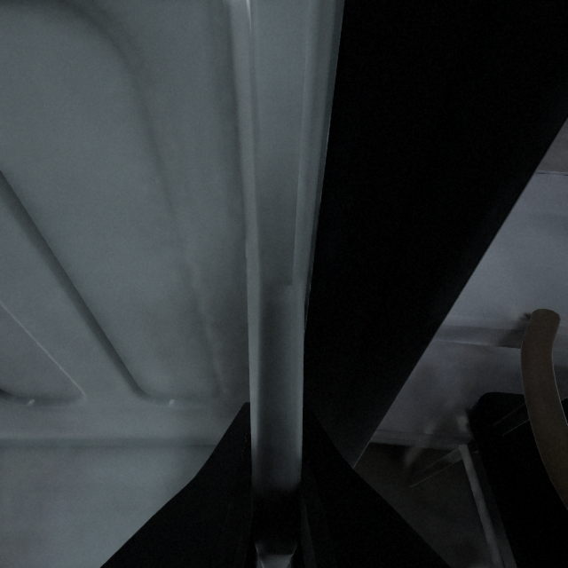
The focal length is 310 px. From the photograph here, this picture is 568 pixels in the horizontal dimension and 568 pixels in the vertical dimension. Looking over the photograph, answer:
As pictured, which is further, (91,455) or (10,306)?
(91,455)

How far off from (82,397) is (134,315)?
0.219ft

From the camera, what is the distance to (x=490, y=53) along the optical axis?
1.80 inches

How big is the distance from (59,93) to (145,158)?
17mm

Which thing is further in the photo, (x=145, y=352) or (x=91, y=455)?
(x=91, y=455)

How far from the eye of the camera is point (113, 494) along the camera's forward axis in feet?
0.500

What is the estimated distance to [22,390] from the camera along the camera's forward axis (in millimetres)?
137

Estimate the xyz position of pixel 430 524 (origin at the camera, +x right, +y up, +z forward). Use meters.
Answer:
(0.393, -0.642, 0.831)

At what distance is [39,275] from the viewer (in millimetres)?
83

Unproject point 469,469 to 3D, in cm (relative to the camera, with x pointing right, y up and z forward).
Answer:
(35.1, -35.1, 58.6)

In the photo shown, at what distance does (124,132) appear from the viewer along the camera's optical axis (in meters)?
0.062

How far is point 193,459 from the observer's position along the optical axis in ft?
0.540

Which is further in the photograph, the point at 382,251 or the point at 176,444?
the point at 176,444

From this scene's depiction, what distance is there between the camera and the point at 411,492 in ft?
2.896

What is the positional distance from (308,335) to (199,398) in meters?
0.075

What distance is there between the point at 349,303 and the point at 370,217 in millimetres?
27

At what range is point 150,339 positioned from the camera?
111 mm
